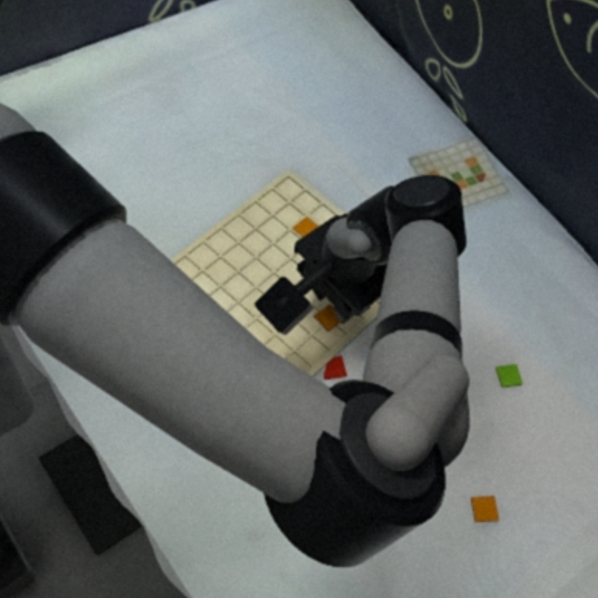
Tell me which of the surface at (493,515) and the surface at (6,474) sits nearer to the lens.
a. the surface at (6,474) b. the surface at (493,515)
b. the surface at (493,515)
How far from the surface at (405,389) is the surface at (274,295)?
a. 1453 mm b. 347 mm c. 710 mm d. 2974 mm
b. 347 mm
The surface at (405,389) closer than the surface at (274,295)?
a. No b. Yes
b. Yes
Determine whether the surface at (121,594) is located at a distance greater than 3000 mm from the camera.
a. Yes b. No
b. No
